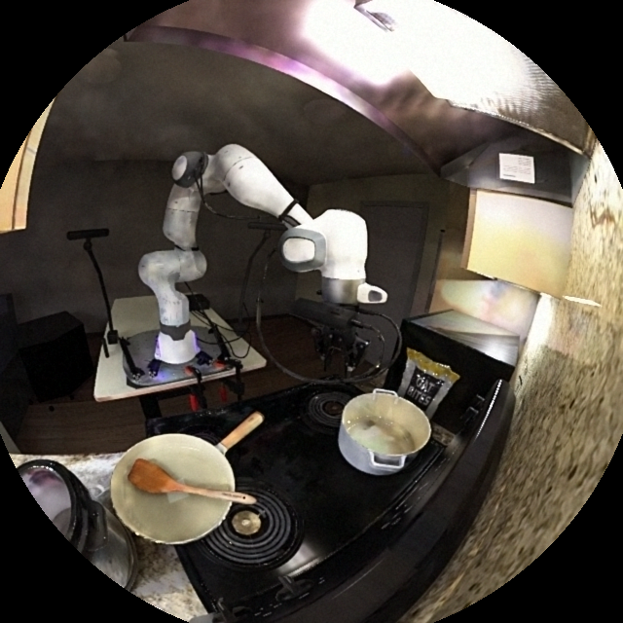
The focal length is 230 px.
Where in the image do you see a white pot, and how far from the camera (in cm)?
(384, 436), 57.4 cm

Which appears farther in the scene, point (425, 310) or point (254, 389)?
point (254, 389)

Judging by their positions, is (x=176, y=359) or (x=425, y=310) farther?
(x=425, y=310)

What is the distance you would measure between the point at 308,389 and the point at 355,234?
0.614 metres

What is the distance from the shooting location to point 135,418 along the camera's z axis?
54.11 inches

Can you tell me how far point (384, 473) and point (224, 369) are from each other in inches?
25.22

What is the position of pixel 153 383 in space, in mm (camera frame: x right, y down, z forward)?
(-524, 237, 613)

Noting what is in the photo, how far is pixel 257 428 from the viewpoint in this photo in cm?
59.7

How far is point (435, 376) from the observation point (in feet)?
2.216

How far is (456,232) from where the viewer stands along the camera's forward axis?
1.144 meters

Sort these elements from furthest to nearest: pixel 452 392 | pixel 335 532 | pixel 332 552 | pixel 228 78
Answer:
pixel 228 78 → pixel 452 392 → pixel 335 532 → pixel 332 552

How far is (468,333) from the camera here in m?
0.766

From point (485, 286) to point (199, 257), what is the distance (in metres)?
1.406

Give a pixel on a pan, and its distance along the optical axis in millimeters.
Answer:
(206,513), 291 millimeters

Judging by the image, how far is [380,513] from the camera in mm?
362

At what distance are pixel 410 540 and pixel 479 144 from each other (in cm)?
80.7

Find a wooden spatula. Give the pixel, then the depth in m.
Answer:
(154, 482), 0.320 m

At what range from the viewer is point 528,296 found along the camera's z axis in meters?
0.836

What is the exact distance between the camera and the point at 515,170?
0.339 metres

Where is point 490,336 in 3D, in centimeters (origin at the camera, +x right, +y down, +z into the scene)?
(75.5, 10.5, 76.6)
